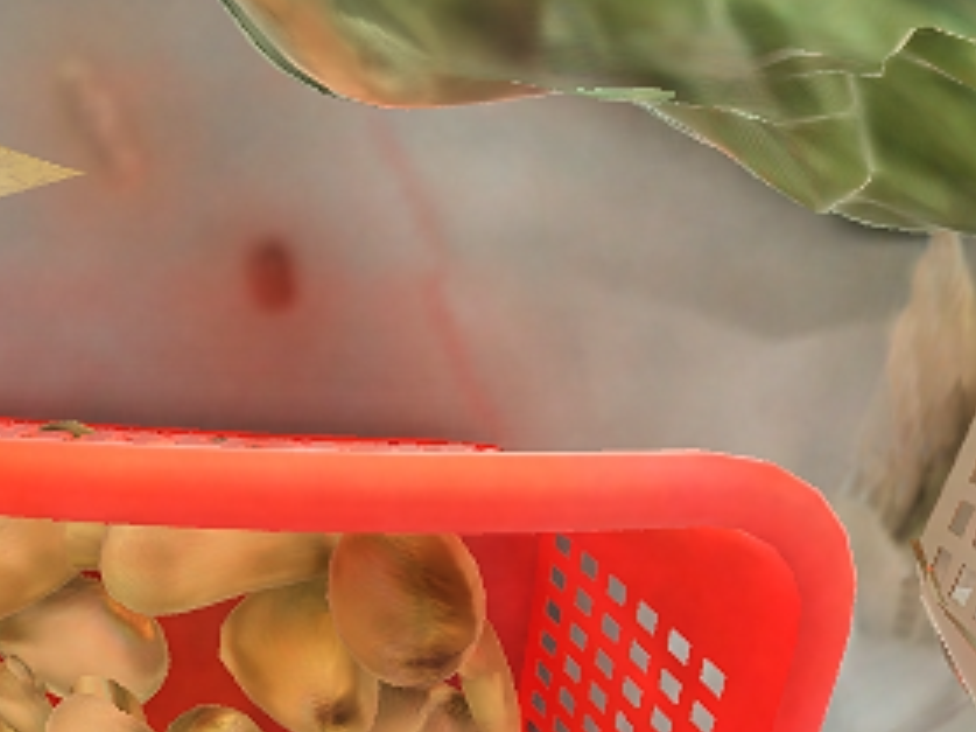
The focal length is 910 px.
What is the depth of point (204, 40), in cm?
20.8
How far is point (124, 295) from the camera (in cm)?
22.0
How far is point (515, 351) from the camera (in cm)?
23.3
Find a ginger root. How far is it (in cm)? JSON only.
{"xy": [369, 611], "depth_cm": 19.1}
